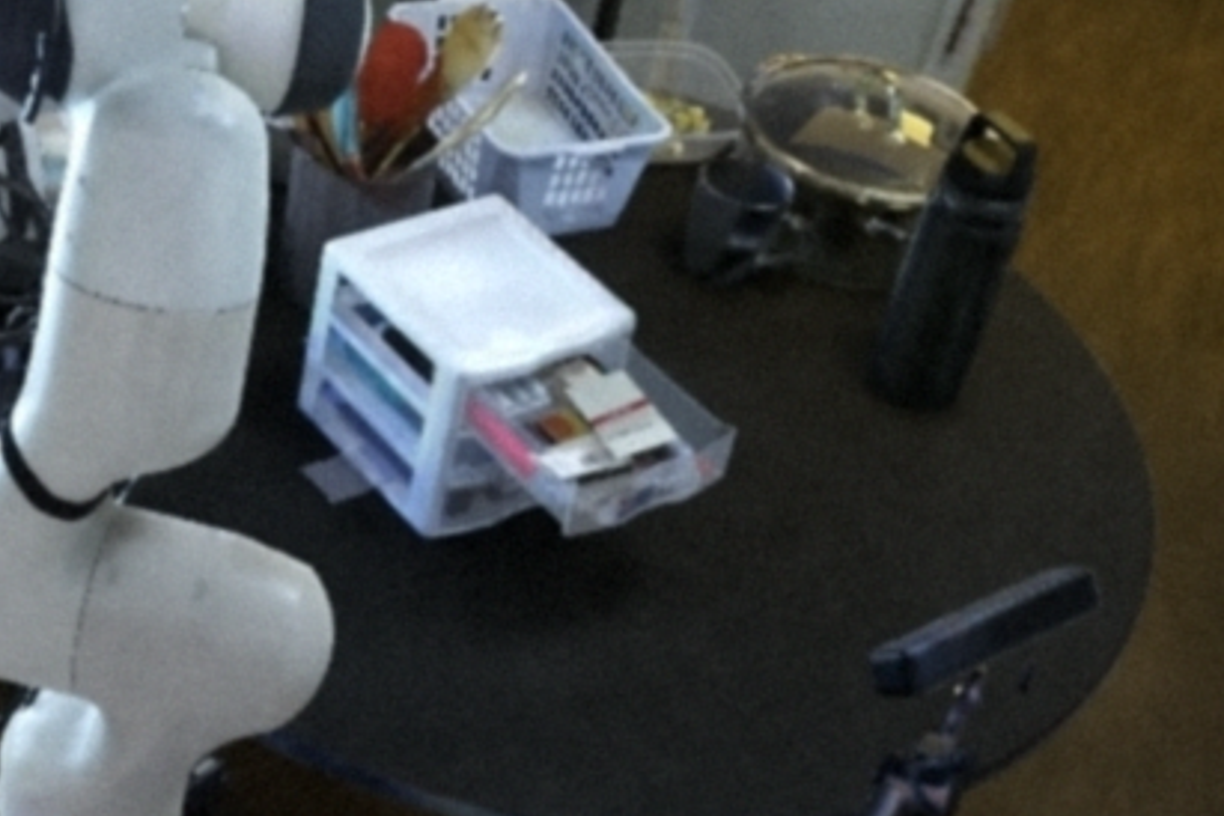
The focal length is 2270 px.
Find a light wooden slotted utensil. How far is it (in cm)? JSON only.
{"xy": [466, 64], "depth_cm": 200.7}
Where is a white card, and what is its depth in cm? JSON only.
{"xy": [614, 418], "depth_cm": 177.2}
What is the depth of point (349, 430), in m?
1.936
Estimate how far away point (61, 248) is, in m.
1.149
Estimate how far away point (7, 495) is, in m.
1.194
